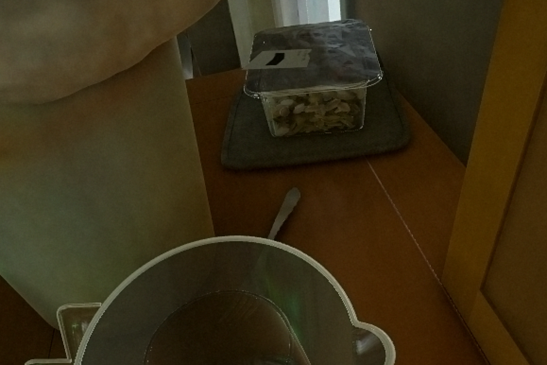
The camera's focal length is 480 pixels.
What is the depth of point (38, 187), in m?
0.261
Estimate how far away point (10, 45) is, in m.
0.209
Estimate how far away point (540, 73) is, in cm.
22.1
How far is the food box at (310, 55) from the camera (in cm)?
53.4
